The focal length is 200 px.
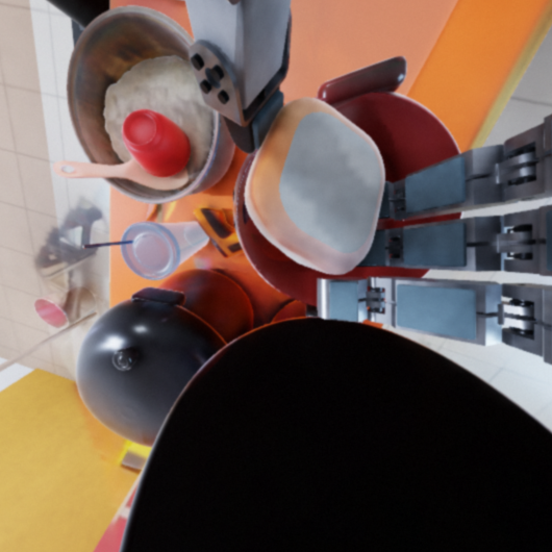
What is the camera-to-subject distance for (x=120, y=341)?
0.903ft

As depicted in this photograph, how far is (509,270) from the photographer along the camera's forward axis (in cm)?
9.5

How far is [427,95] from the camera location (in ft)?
1.004

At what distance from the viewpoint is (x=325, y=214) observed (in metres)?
0.099

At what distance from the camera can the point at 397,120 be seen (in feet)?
0.687

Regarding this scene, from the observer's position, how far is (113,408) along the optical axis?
1.014 ft

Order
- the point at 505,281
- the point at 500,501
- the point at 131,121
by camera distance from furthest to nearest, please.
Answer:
1. the point at 505,281
2. the point at 131,121
3. the point at 500,501

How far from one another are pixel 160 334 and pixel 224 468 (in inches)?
7.64

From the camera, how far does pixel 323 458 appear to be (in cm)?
13.9

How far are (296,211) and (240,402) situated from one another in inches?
5.93

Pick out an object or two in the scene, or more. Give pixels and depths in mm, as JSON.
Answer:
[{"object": "translucent plastic cup", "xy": [194, 239], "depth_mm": 382}, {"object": "pale pink rice paddle", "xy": [99, 170], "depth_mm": 300}, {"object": "red cup", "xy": [156, 135], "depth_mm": 252}]

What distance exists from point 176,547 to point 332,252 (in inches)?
6.16

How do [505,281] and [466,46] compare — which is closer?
[466,46]

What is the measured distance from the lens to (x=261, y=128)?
0.282 feet

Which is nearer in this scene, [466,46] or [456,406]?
[456,406]

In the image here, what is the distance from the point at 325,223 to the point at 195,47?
7.9 cm

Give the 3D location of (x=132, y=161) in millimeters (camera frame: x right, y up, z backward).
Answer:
(-234, 190, -307)

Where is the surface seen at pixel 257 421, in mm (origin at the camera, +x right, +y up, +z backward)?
(-14, -99, -156)
